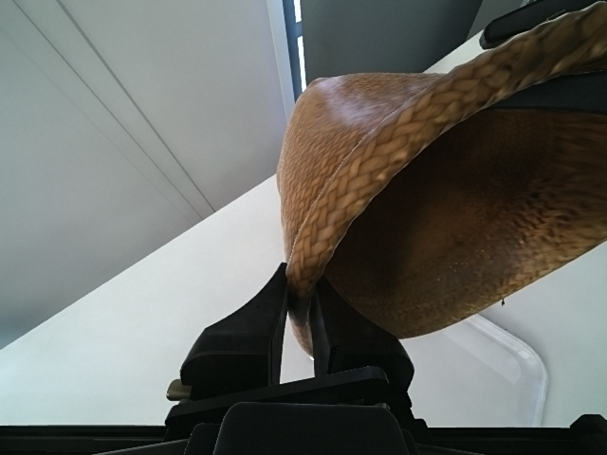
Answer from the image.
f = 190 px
**Question:** Tell me the distance from the camera to the point at 105,377. Answer in inches. Number only.
**Answer:** 11.2

**Question:** distance camera the point at 389,247
Answer in inches. Number only.
**Answer:** 10.8

**Question:** If I'm looking through this camera, how far away is the point at 378,55 (inches)? Number only.
**Answer:** 47.2

**Question:** I'm checking: the point at 383,35 further than 30 inches from the camera?
**Answer:** Yes

**Question:** How much depth separates the point at 538,322 from the point at 351,64 (inches)? Number only.
**Answer:** 31.8

**Question:** Straight-line distance, the point at 538,322 to the point at 383,35 (inches)? Number only.
**Answer:** 60.7

